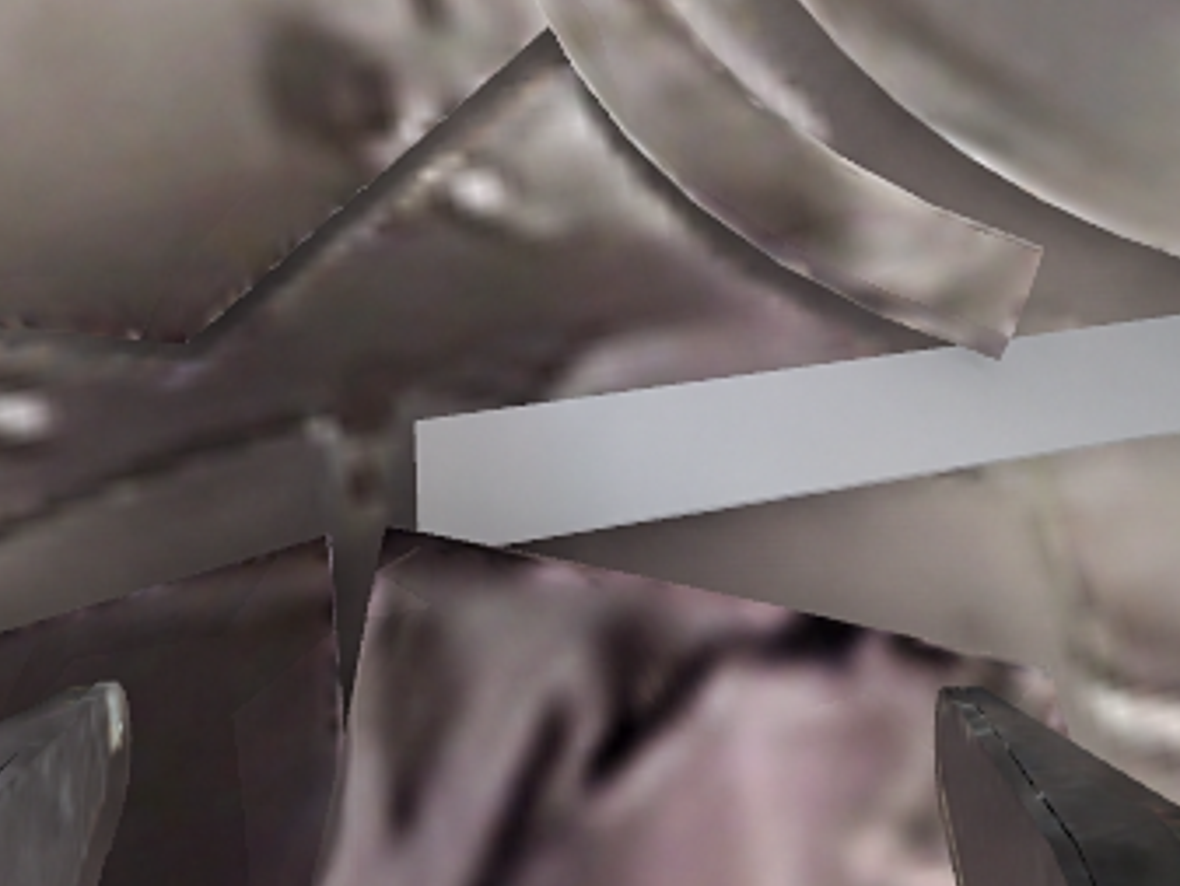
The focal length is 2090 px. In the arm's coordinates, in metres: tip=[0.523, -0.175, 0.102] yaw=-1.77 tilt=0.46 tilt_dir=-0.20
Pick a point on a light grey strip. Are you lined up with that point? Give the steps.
Light grey strip: at (964, 418)
Going straight down, the gripper lands at: (550, 734)
Offset right in the image ≈ 0.038 m
Offset up in the image ≈ 0.030 m
Image right, in the arm's axes = (cos(yaw), sin(yaw)) = (cos(-1.77), sin(-1.77)) = (-0.198, -0.980)
Image up, in the arm's axes = (-sin(yaw), cos(yaw)) = (0.980, -0.198)
Move = offset right × image right + offset up × image up = 0.038 × (-0.198, -0.980) + 0.030 × (0.980, -0.198) = (0.022, -0.043) m
Goal = tip + move = (0.523, -0.175) + (0.022, -0.043) = (0.545, -0.218) m
Length of the move = √(0.022² + (-0.043)²) = 0.048 m
Lined up (within 0.02 m)? 0.048 ≥ 0.02, so no
